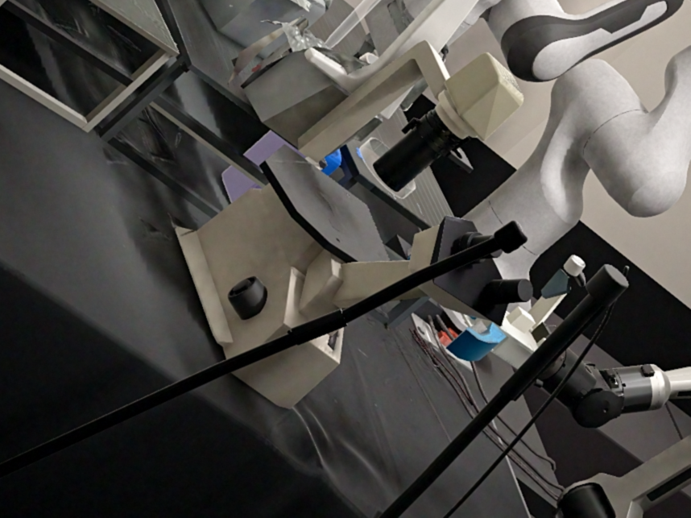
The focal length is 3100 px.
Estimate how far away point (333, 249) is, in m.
3.603
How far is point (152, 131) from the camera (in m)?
3.986
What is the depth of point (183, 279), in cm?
369.7
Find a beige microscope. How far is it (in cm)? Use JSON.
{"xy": [280, 266], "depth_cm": 363.9}
